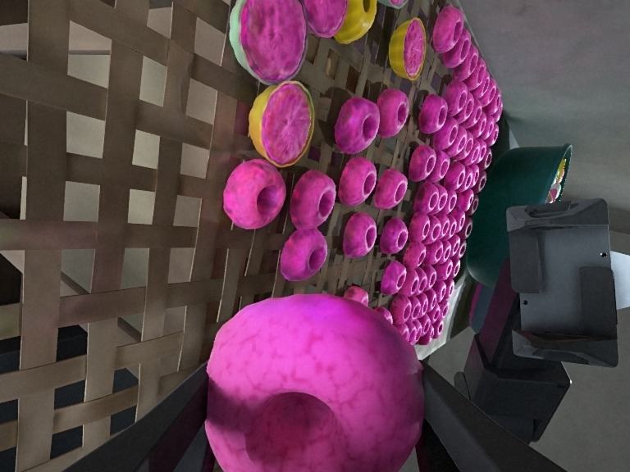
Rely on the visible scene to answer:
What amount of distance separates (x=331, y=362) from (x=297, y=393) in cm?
2.5

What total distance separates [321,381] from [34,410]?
0.235 m

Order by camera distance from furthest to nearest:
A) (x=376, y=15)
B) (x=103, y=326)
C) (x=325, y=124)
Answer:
(x=376, y=15)
(x=325, y=124)
(x=103, y=326)

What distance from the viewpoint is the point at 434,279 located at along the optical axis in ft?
2.594

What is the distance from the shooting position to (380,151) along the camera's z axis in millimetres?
491

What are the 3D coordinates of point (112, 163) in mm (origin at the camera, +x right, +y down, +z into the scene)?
(-120, -43, 225)

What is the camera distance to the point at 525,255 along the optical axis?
31.5 centimetres

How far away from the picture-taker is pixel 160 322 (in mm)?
283

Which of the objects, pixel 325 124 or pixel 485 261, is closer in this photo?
pixel 325 124

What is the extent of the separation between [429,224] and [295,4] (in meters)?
0.483

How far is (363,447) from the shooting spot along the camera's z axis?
0.081 metres

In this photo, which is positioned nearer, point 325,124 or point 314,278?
point 325,124

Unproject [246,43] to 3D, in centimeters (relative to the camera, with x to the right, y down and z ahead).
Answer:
(-4.4, -12.5, 24.6)

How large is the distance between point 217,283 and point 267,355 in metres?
0.245

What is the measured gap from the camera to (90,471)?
0.058 meters

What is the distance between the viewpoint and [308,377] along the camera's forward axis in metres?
0.081

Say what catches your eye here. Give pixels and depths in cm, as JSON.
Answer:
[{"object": "pink filling", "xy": [292, 120], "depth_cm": 29.6}, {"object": "pink ring", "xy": [358, 188], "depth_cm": 41.5}]

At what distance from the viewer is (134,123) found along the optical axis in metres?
0.229
